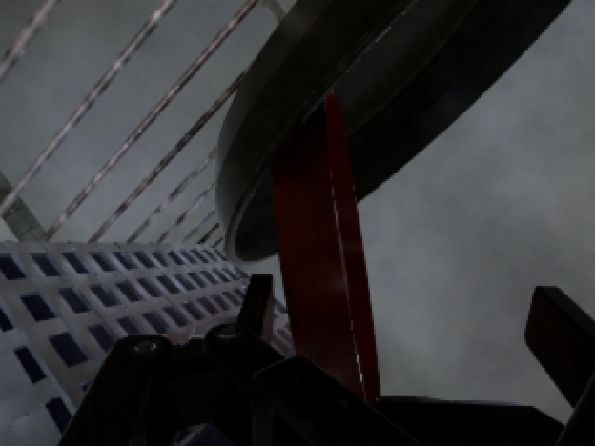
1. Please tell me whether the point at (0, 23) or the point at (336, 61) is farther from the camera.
The point at (0, 23) sits farther back.
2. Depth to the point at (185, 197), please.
The camera is 609 mm from the point at (185, 197).
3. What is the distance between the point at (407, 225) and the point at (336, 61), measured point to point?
About 441 mm apart.
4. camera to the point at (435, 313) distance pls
That's 544 mm.
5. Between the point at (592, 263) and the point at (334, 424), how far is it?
Looks like 547 mm.
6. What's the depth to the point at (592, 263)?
Estimated at 521 mm.
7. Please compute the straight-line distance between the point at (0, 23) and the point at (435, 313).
Around 693 mm, point to point.
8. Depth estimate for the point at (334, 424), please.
I'd estimate 79 mm.
